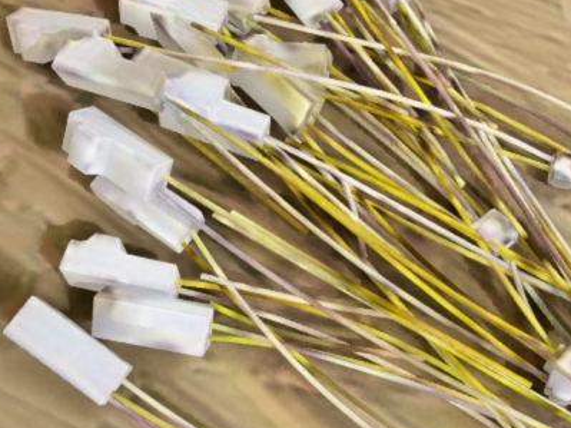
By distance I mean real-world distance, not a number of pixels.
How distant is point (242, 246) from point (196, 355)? approximately 29 millimeters
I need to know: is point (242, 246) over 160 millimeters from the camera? yes
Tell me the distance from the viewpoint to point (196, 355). approximately 199 millimeters
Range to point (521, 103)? approximately 214 millimeters
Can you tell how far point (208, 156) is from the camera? approximately 223 millimeters
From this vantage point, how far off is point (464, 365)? approximately 199 millimeters
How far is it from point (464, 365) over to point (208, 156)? approximately 80 millimeters
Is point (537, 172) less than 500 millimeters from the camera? yes
